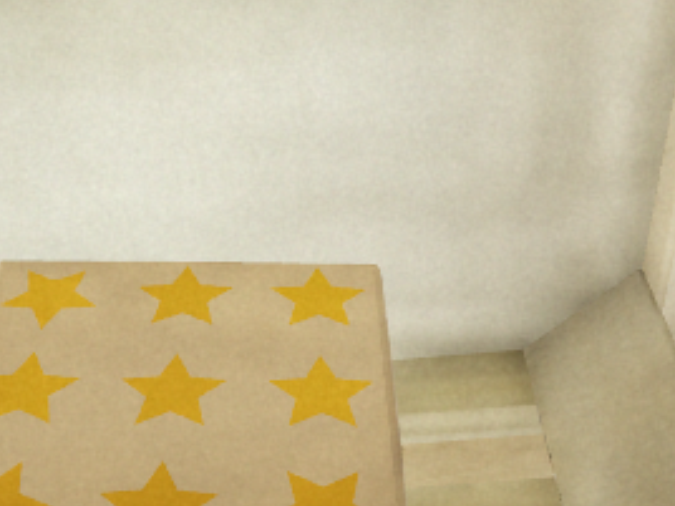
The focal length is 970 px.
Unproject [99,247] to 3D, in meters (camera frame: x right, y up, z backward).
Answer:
(-0.031, 0.000, -0.124)

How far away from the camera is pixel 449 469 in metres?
0.16

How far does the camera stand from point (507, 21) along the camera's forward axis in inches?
4.31

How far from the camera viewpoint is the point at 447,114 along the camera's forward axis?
116mm

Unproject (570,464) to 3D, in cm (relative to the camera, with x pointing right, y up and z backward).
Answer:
(2.9, -2.6, -11.9)

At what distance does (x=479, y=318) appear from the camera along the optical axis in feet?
0.44

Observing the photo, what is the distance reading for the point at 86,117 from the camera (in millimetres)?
113

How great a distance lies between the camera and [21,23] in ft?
0.35

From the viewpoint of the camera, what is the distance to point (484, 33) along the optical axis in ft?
0.36

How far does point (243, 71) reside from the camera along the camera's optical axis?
111 mm

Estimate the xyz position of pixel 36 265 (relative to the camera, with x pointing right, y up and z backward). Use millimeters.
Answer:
(-23, -1, -73)

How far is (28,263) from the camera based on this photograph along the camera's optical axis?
0.239 feet
